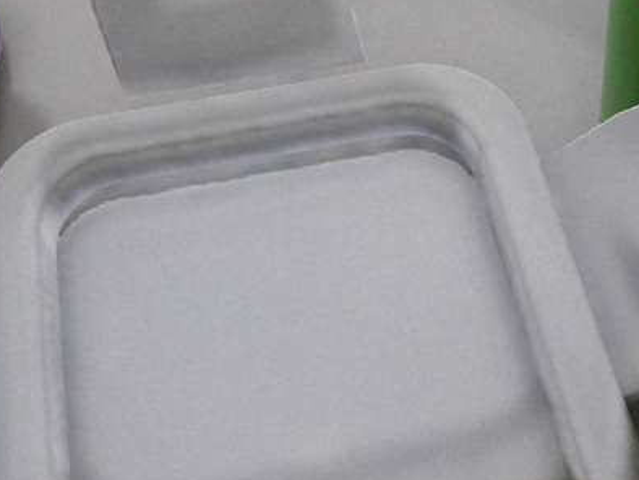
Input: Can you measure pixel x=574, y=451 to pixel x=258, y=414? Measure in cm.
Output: Approx. 3.2 centimetres
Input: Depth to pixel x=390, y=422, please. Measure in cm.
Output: Approx. 8.9 centimetres
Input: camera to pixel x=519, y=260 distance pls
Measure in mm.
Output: Approx. 92 millimetres
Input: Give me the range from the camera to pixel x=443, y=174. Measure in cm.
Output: Approx. 10.3 centimetres
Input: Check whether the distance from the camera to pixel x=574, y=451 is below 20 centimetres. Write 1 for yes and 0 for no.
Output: 1
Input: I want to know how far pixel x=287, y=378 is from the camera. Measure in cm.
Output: Approx. 9.2 centimetres
